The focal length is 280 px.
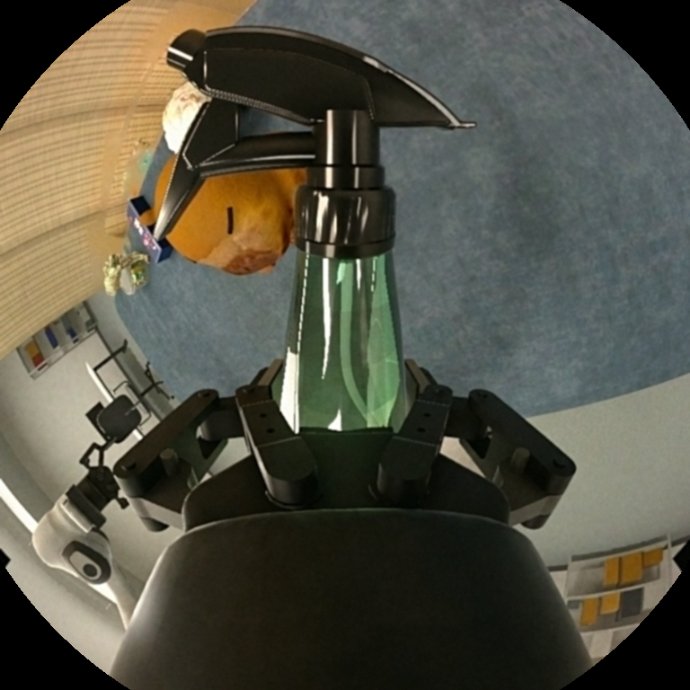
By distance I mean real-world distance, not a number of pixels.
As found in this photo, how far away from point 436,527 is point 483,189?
290 millimetres

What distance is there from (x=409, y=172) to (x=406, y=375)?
0.222 m

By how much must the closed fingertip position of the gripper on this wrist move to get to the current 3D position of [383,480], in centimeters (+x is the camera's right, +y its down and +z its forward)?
(0.9, 1.3, -9.7)

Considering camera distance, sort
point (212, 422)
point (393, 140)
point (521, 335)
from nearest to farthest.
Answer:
point (212, 422) < point (393, 140) < point (521, 335)

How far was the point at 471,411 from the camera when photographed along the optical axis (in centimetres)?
10.3

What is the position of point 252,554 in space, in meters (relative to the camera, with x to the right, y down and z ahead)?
(-0.009, 0.021, 0.022)

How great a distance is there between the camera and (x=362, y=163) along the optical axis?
2.45 inches

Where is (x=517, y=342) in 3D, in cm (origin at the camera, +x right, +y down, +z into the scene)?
(20.6, -0.3, 29.0)

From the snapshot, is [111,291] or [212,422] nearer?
[212,422]

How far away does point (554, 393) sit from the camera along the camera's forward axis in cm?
29.7

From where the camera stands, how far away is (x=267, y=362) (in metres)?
0.526

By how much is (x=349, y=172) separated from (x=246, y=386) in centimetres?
8.7

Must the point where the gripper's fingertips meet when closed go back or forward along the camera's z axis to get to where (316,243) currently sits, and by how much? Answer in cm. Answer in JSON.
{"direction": "back", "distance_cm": 8.3}

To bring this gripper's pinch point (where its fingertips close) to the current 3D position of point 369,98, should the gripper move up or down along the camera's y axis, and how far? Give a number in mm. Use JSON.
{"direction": "up", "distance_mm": 80}

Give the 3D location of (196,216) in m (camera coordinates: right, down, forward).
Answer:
(-0.104, -0.090, 0.162)

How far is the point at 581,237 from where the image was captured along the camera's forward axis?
0.195 m

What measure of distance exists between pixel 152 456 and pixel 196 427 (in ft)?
0.078

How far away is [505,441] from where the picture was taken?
0.080 metres

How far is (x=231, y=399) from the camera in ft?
0.365

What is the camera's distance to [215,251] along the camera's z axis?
0.190 meters

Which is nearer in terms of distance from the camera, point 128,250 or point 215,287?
point 215,287

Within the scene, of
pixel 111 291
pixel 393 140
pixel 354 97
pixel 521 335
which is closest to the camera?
pixel 354 97

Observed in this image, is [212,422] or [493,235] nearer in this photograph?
[212,422]

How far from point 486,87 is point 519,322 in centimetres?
25.4

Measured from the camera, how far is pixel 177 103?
0.634ft

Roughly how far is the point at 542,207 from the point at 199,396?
311 mm

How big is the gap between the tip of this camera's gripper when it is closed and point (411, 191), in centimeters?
21.4
